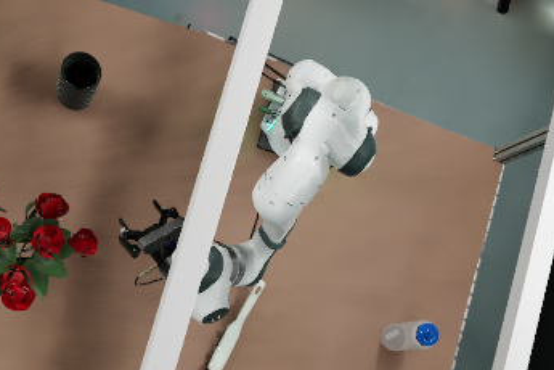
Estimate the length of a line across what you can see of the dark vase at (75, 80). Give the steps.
True size ≈ 9.0 cm
Edges: (59, 75), (97, 87)
Size in the image = √((97 - 59)² + (87 - 75)²) = 40 px
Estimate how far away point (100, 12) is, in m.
2.517
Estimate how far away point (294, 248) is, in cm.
267.1
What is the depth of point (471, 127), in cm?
372.7
